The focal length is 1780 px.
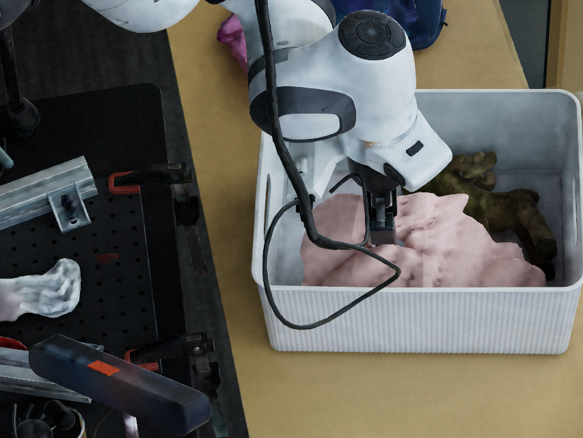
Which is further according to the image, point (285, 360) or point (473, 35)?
point (473, 35)

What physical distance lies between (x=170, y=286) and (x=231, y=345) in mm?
111

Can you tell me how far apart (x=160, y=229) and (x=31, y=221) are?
0.544 ft

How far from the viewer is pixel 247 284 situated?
2218 millimetres

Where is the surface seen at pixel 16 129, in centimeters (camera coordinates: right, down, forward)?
(-36.4, -11.8, 235.1)

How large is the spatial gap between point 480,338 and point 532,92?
1.007ft

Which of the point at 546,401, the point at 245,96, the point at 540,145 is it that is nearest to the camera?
the point at 546,401

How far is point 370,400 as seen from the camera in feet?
6.925

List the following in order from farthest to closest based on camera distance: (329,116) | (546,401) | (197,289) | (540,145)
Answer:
(197,289), (540,145), (546,401), (329,116)

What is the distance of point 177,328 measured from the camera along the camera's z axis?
2171 millimetres

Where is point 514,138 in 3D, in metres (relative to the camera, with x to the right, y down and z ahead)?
(0.279, -0.101, 2.226)

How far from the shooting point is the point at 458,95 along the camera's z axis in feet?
7.114

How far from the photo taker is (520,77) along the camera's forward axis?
2371mm

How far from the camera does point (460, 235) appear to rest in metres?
2.111

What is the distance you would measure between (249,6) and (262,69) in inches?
3.12

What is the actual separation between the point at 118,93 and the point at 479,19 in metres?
0.503

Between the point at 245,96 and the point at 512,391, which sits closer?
the point at 512,391

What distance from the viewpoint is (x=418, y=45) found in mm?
2372

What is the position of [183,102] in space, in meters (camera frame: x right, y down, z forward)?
(-0.145, -0.156, 2.390)

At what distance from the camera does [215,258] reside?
2.243 metres

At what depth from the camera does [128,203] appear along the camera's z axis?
2270 mm

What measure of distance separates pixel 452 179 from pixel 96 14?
144.8 cm
